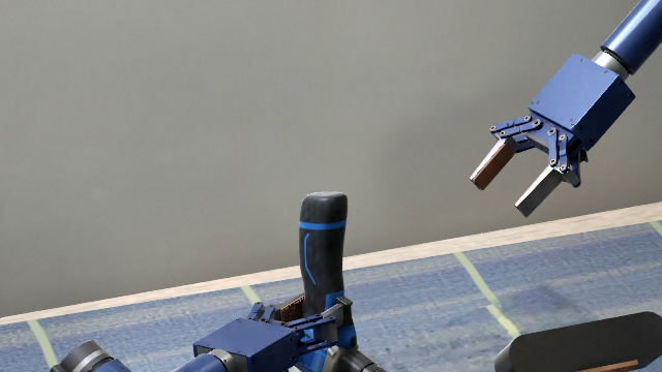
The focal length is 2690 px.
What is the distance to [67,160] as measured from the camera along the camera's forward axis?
12.001 ft

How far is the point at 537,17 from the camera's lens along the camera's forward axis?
382.1 cm

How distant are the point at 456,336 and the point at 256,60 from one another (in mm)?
471

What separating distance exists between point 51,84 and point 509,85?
0.685 m

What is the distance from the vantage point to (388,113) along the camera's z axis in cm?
380.9

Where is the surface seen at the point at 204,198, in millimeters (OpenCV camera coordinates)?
(-177, 18, 3767)

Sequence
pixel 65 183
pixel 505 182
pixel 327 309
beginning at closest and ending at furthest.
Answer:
pixel 327 309 < pixel 65 183 < pixel 505 182

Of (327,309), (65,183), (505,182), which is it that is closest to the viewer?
(327,309)

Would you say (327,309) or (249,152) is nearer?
(327,309)

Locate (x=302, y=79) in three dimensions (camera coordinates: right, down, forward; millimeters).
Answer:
(-39, -148, 3730)

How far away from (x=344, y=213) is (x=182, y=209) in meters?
0.780

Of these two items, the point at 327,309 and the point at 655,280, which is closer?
the point at 327,309

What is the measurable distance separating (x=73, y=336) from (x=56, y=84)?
0.356m

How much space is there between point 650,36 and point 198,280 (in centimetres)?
109.5

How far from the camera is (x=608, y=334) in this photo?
239.1cm

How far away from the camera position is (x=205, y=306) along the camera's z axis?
376.5 centimetres

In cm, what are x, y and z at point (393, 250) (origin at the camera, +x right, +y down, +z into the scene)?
(9.1, 9.4, 391.1)

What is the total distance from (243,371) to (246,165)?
0.896m

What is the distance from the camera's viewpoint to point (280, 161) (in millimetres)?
3783

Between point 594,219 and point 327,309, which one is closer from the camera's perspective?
point 327,309

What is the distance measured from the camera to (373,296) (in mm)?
3799

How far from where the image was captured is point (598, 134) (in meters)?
2.908

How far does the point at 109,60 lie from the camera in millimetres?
3605
